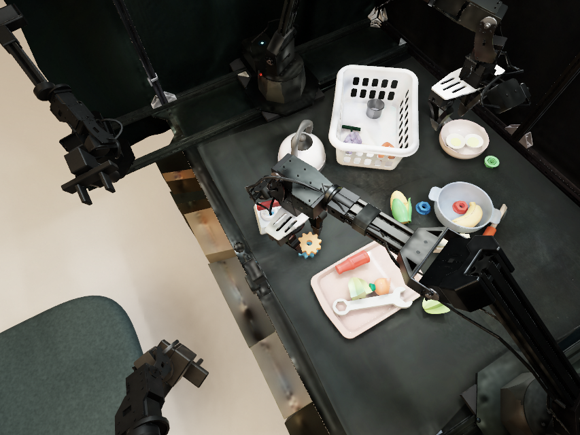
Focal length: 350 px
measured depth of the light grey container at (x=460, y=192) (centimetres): 83.6
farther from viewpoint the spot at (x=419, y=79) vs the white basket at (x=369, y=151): spot at (x=419, y=79)
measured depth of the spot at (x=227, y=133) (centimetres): 96.1
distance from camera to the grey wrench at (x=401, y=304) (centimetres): 71.7
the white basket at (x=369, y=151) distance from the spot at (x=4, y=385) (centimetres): 111.9
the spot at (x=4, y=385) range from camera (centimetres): 90.7
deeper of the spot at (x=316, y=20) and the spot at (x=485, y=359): spot at (x=316, y=20)
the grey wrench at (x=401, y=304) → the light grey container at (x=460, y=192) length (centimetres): 31.8
